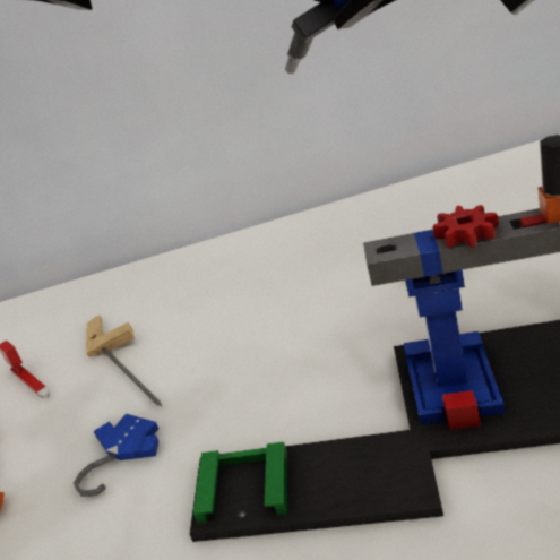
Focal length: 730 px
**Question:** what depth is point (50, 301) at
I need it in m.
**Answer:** 0.818 meters

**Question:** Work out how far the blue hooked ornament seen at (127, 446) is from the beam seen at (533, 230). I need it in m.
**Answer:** 0.339 meters

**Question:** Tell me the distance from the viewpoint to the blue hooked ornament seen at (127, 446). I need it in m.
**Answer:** 0.577 meters

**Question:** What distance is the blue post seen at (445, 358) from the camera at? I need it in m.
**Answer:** 0.532 meters

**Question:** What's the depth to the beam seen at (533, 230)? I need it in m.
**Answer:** 0.474 meters

